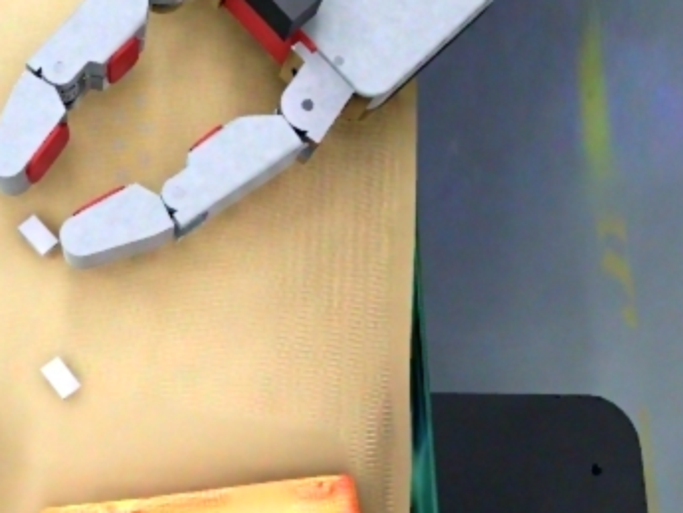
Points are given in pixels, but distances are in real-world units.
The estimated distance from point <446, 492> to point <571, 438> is 15.7 centimeters.
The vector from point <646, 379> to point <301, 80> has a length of 107.3 centimeters.
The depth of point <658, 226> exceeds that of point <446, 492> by 44.2 centimeters.
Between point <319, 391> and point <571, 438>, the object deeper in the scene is point <571, 438>.
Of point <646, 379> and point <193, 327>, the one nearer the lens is point <193, 327>.
